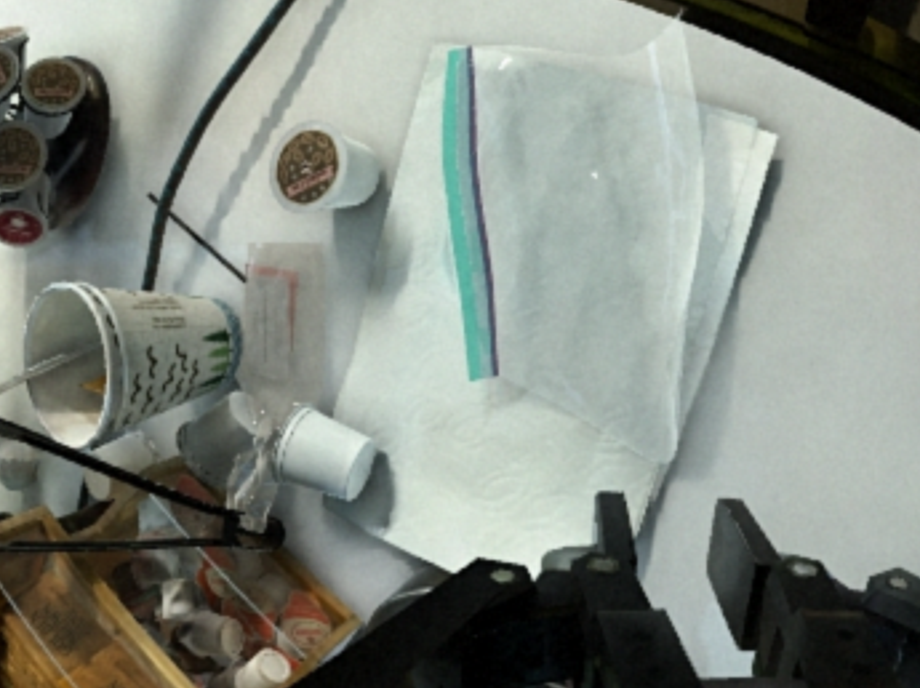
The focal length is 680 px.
Question: How far would the fingers have to move in a straight line to touch the white coffee pod at pixel (337,164)?
Options: 24.9 cm | 43.7 cm | 14.2 cm
Answer: 24.9 cm

Question: Which side of the fingers is the paper cup at pixel (81,313) on, and how far over?
Options: 30.1 cm right | 30.1 cm left
Answer: 30.1 cm left

Question: If I want the fingers aimed exactly at the patterned paper cup at pixel (169,334), how do I shift them without going forward?
Options: 23.7 cm right, 3.1 cm down | 23.7 cm right, 3.1 cm up | 23.7 cm left, 3.1 cm down | 23.7 cm left, 3.1 cm up
Answer: 23.7 cm left, 3.1 cm up

Question: Left/right offset of the zip bag at pixel (606,166) with respect to the end effector?
Answer: 0.3 cm left

Question: Tell me the gap between the fingertips and the surface at (132,438).
Options: 90.8 cm | 42.8 cm | 192.4 cm
Answer: 42.8 cm

Question: In the gripper's camera frame: up or down to point at the paper cup at pixel (81,313)?
Options: up | down
Answer: up

Question: Side of the surface at (238,676) with respect to the end effector: left or right?
Options: right | left
Answer: left

